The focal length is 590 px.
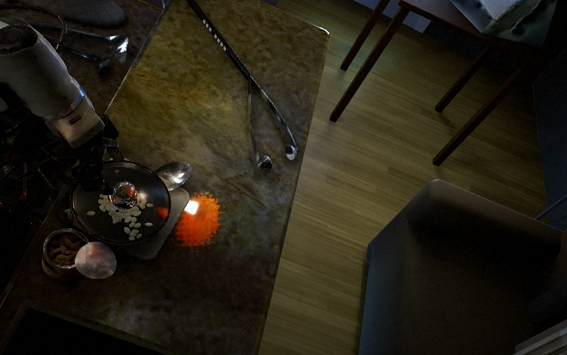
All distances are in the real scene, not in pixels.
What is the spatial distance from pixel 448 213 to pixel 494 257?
1.087 feet

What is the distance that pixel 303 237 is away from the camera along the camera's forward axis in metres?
2.732

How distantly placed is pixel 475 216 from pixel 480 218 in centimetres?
2.4

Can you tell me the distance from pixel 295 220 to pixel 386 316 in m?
0.691

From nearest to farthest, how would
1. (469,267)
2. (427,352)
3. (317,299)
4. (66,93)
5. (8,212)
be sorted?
(66,93), (8,212), (427,352), (469,267), (317,299)

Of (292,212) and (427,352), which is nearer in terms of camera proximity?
(427,352)

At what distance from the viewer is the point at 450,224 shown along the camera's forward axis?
2370mm

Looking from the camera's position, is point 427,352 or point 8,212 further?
point 427,352

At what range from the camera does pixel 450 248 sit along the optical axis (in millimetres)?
2403

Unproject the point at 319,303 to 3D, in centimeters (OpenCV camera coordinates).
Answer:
(15.6, 55.0, 256.2)

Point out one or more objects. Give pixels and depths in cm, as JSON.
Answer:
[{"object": "shiny metal utensil", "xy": [122, 41], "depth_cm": 172.0}, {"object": "dark pan", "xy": [68, 178], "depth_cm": 119.3}, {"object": "can lid", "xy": [104, 260], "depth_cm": 110.2}, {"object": "metal spoon", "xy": [171, 174], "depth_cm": 133.0}]

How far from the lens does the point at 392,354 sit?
2092mm

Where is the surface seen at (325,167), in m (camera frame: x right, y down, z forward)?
(0.215, -0.051, 3.029)

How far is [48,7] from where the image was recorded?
5.573ft

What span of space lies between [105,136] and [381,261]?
1.654 metres

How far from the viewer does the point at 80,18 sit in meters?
1.720

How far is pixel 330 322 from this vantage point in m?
2.528

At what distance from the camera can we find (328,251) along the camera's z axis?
273.5 centimetres
